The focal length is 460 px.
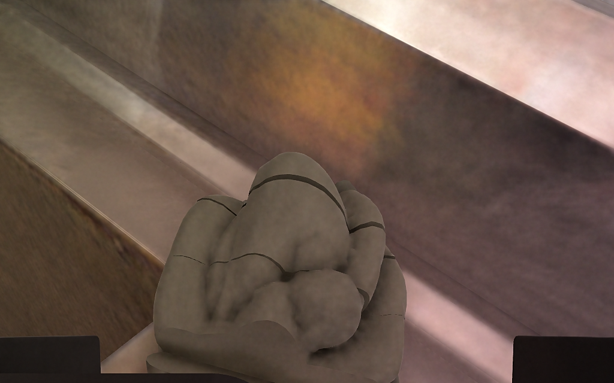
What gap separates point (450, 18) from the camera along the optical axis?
0.188 metres

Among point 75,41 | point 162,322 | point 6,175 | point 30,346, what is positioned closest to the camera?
point 30,346

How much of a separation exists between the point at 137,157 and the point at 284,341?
14.5 cm

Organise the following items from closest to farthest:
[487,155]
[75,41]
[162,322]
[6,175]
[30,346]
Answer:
[30,346], [162,322], [487,155], [6,175], [75,41]

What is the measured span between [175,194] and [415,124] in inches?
4.51

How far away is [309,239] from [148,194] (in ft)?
0.343

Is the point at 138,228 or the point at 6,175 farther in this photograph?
the point at 6,175

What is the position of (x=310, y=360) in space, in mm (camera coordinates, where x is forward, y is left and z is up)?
(125, -1, -46)

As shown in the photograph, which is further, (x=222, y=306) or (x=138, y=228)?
(x=138, y=228)

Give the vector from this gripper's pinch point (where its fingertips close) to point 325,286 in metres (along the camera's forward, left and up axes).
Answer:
(0.013, -0.005, 0.016)

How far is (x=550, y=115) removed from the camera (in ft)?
0.575

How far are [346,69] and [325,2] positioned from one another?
0.030 m

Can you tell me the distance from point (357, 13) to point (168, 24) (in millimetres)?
110

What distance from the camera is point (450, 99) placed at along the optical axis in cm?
19.1

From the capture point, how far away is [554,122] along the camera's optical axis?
0.175m

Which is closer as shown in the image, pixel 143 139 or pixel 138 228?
pixel 138 228

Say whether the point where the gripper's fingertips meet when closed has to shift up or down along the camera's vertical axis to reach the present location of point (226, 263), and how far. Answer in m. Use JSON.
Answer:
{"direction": "up", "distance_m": 0.021}

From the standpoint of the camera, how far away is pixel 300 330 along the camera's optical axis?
4.75 inches

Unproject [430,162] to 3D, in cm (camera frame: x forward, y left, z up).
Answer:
(20.4, -5.5, 1.3)

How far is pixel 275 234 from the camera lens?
0.133 meters

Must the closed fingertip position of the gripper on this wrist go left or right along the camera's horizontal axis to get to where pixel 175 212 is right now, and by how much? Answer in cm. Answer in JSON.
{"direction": "left", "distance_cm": 5.9}

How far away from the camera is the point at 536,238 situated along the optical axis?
0.633 feet

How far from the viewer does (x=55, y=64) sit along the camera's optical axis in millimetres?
267

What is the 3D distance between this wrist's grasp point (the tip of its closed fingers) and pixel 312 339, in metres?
0.012

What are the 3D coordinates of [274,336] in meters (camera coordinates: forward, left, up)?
(0.117, 0.008, -0.037)

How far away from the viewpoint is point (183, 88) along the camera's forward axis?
0.260 meters

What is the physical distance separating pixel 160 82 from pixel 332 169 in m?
0.117
